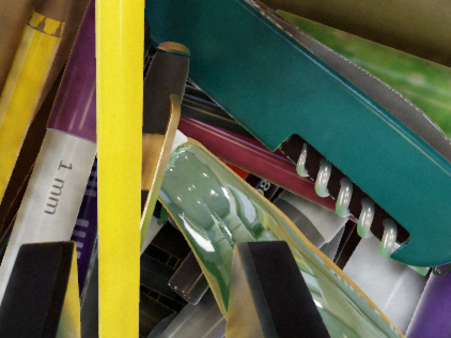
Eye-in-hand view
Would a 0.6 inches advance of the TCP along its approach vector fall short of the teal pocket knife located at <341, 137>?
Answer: yes
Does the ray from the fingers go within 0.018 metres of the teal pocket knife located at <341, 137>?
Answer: no
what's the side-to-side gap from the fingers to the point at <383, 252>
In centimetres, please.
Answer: 4.4 centimetres to the right
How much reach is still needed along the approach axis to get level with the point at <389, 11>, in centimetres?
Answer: approx. 6.0 centimetres
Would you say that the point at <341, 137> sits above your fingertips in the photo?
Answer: yes
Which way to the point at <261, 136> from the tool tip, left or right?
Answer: right
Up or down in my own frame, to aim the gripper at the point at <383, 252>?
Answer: down
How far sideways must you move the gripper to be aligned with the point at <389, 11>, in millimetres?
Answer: 52 millimetres to the right
